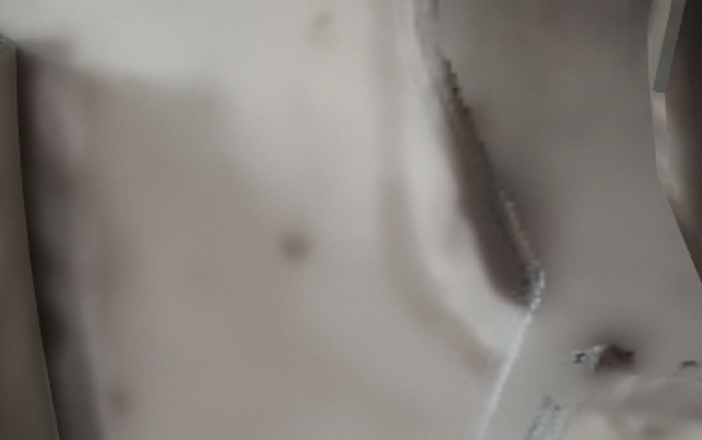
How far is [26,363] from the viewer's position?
10.65 inches

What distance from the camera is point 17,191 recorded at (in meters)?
0.267

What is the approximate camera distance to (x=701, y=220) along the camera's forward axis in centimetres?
21.0

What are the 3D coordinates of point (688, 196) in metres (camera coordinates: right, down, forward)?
(0.063, -0.004, 0.208)

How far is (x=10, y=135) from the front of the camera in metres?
0.259

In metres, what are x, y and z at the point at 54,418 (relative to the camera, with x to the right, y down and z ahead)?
(-0.077, 0.052, 0.292)

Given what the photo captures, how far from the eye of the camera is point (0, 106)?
9.82 inches

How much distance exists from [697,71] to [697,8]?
0.037 ft

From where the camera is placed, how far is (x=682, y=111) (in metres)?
0.203

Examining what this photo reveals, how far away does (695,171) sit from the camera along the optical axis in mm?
206

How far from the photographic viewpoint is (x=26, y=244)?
0.902 feet

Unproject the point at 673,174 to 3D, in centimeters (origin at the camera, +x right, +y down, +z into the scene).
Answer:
(5.9, -0.8, 20.7)

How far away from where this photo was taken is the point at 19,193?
26.9 centimetres
